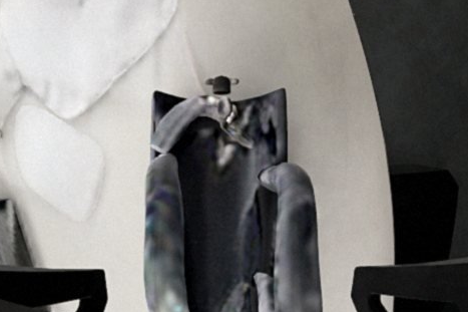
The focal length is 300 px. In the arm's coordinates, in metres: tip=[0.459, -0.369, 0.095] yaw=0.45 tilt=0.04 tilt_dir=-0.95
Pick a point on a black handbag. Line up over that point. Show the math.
Black handbag: pixel (235, 229)
Where the gripper would land: (224, 219)
Gap right in the picture ≈ 0.007 m
Gap up in the picture ≈ -0.007 m
Picture right, in the arm's axes = (cos(yaw), sin(yaw)) = (cos(0.45), sin(0.45)) = (0.900, 0.435)
Picture up, in the arm's axes = (-sin(yaw), cos(yaw)) = (-0.435, 0.900)
Move = gap right · picture right + gap up · picture up = 0.007 · (0.900, 0.435) + (-0.007) · (-0.435, 0.900) = (0.009, -0.003) m
New position = tip + move = (0.459, -0.369) + (0.009, -0.003) = (0.468, -0.372) m
Distance to move = √(0.009² + (-0.003)²) = 0.009 m
Lined up to begin with (within 0.02 m)? 0.009 < 0.02, so yes
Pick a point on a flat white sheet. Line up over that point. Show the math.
Flat white sheet: pixel (89, 14)
Where the gripper would land: (224, 219)
Gap right in the picture ≈ -0.152 m
Gap up in the picture ≈ 0.197 m
Picture right, in the arm's axes = (cos(yaw), sin(yaw)) = (cos(0.45), sin(0.45)) = (0.900, 0.435)
Picture up, in the arm's axes = (-sin(yaw), cos(yaw)) = (-0.435, 0.900)
Move = gap right · picture right + gap up · picture up = -0.152 · (0.900, 0.435) + 0.197 · (-0.435, 0.900) = (-0.222, 0.111) m
New position = tip + move = (0.459, -0.369) + (-0.222, 0.111) = (0.237, -0.258) m
Distance to move = √((-0.222)² + 0.111²) = 0.248 m
Lined up to begin with (within 0.02 m)? 0.248 ≥ 0.02, so no
